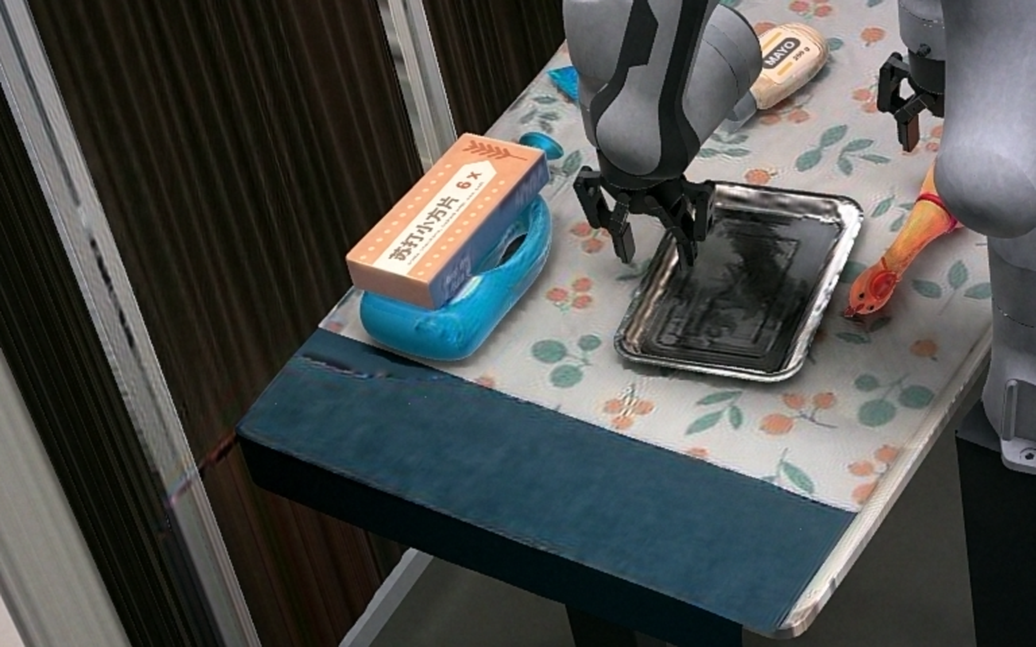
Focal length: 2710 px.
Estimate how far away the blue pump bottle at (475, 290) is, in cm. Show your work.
True size ≈ 19.2 cm
Edges: (381, 343), (550, 248)
Size in the image = √((550 - 381)² + (343 - 248)²) = 194 px
Distance from the camera = focal length · true size / size in the image = 2710 · 19.2 / 194 = 268.2 cm
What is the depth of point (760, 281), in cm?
259.9
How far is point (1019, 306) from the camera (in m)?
2.28
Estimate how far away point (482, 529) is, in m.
2.44
